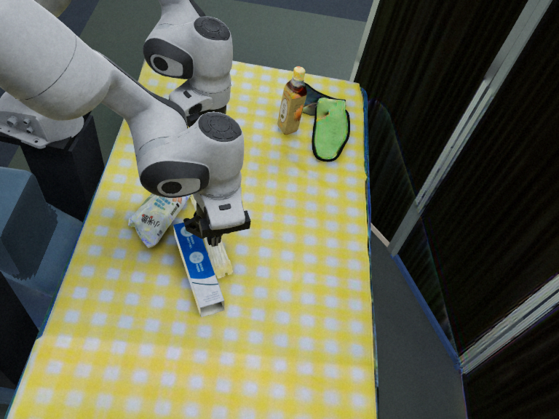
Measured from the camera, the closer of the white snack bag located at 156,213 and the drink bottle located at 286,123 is the white snack bag.
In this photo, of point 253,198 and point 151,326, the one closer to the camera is point 151,326.
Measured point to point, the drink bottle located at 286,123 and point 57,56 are 836 millimeters apart.
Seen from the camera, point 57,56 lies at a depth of 581 millimeters.
